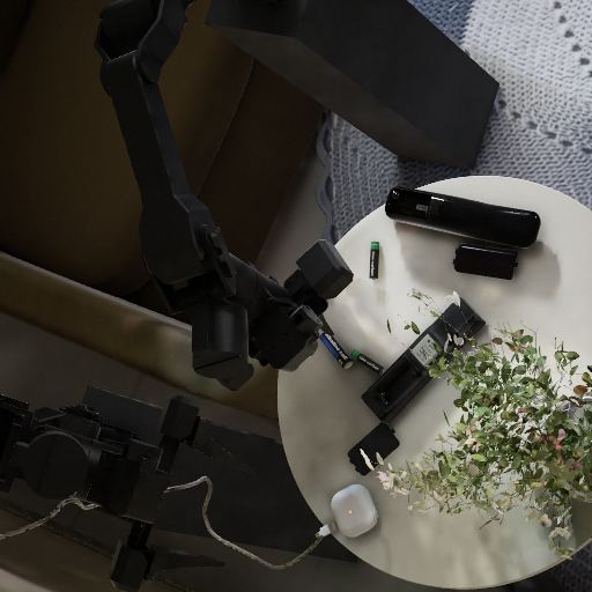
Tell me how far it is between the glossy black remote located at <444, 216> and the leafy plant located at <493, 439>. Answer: Approx. 33 cm
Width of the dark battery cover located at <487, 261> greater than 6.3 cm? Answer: No
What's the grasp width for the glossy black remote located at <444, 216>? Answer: Approx. 4 cm
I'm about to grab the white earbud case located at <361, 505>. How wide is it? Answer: Approx. 5 cm
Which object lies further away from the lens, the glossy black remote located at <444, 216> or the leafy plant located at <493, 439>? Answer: The glossy black remote
